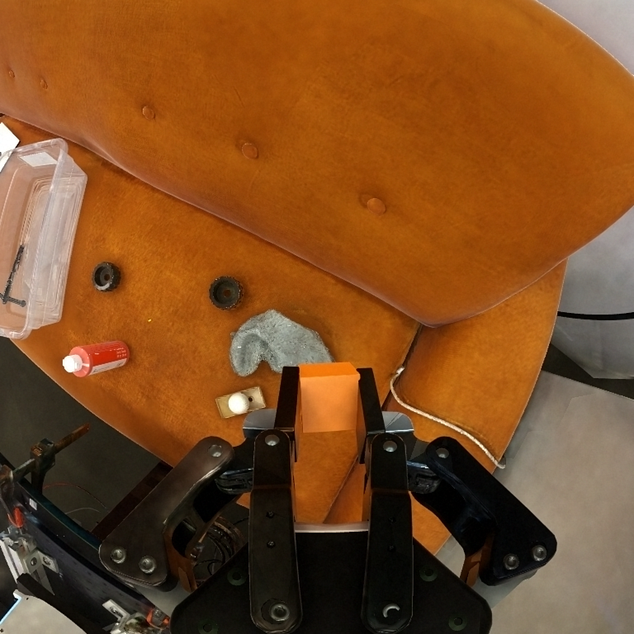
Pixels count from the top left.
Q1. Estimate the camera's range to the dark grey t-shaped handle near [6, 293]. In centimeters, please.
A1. 51.7 cm

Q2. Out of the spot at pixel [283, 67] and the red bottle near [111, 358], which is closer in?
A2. The spot at pixel [283, 67]

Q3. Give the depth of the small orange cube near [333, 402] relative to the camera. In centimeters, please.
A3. 13.4 cm

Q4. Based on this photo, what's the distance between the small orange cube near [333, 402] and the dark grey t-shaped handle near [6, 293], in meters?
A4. 0.833 m

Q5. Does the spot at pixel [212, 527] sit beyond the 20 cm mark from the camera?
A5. Yes

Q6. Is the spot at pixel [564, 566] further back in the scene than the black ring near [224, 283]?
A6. No

